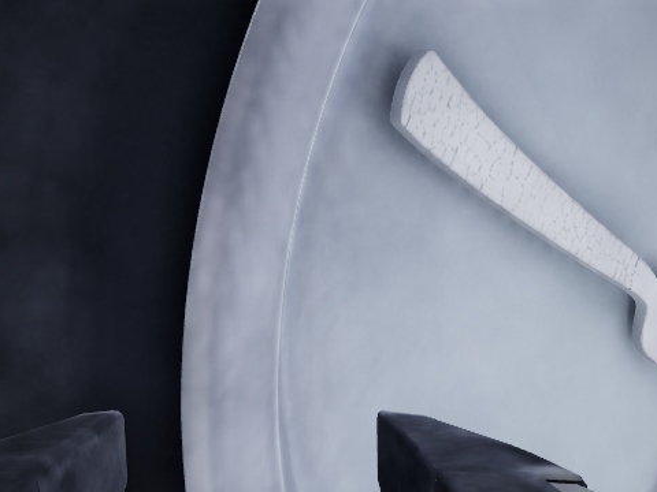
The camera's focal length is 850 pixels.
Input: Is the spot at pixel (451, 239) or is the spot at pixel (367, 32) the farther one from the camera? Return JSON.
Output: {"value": "spot at pixel (451, 239)"}
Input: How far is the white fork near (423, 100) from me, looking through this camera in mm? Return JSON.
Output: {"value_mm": 155}
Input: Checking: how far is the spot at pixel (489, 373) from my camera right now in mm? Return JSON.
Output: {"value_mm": 199}
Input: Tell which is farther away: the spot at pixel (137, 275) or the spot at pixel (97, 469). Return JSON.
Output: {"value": "spot at pixel (137, 275)"}
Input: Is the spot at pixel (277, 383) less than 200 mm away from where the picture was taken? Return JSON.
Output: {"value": true}
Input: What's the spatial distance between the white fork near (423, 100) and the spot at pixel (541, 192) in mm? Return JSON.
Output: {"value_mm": 48}
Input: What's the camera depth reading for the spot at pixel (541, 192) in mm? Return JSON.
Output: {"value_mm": 189}
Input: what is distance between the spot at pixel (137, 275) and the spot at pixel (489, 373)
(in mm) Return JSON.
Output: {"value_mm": 100}
